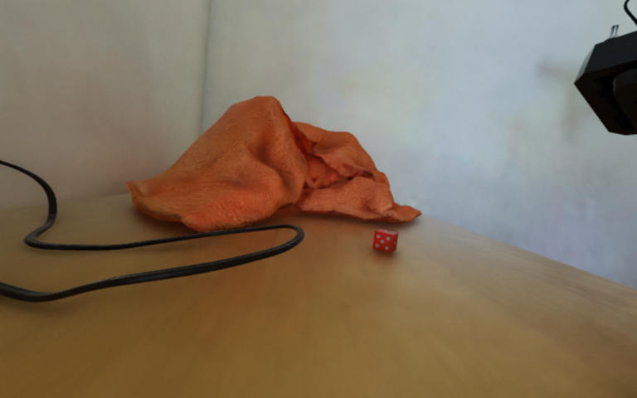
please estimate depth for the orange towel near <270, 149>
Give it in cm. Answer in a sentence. In this image, the depth of the orange towel near <270, 149> is roughly 30.0 cm.
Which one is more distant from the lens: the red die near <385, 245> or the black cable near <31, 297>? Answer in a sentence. Of the red die near <385, 245> and the black cable near <31, 297>, the more remote from the camera is the red die.
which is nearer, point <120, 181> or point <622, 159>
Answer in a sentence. From the camera's viewpoint, the closer of point <120, 181> and point <622, 159> is point <120, 181>.
